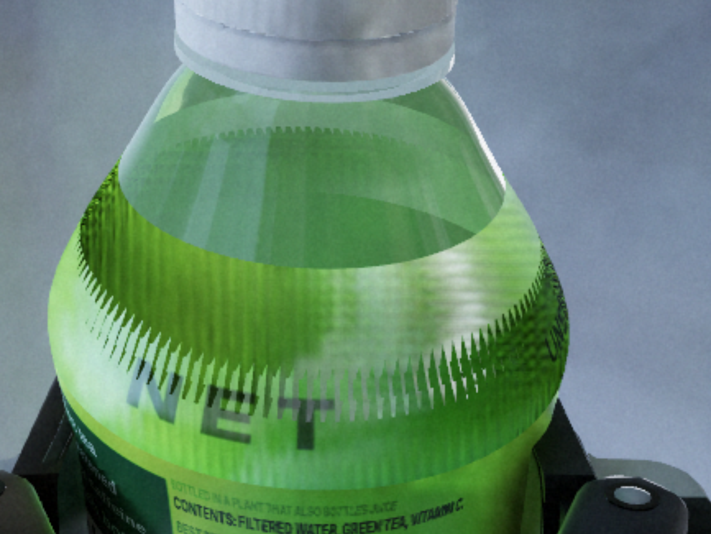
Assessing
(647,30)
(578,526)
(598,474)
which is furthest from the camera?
(647,30)

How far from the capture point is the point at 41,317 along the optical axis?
33.1 centimetres

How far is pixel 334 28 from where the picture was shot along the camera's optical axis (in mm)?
121

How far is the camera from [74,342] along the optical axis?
0.455ft

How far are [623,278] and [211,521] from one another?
0.753 feet

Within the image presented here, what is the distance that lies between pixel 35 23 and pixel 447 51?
21.8 cm

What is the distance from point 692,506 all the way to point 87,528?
0.247 feet

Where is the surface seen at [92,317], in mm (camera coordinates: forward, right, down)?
(137, -30, 6)

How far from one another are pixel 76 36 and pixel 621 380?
178 mm

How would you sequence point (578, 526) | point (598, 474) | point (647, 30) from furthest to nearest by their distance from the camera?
point (647, 30) → point (598, 474) → point (578, 526)

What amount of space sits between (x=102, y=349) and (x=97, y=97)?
8.06 inches

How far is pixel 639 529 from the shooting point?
4.94 inches

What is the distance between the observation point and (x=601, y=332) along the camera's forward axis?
0.346m

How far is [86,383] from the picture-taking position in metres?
0.137

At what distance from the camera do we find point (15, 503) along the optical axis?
0.127m

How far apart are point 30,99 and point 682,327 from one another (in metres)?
0.191

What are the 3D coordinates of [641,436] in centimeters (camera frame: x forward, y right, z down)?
(34.9, 8.0, 4.8)

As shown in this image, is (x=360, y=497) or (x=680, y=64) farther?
(x=680, y=64)

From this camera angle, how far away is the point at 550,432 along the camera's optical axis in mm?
150

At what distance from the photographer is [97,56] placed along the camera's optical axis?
327 mm

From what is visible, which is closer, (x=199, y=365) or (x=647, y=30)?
(x=199, y=365)

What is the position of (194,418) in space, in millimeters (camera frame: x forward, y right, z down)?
(129, -17, 16)
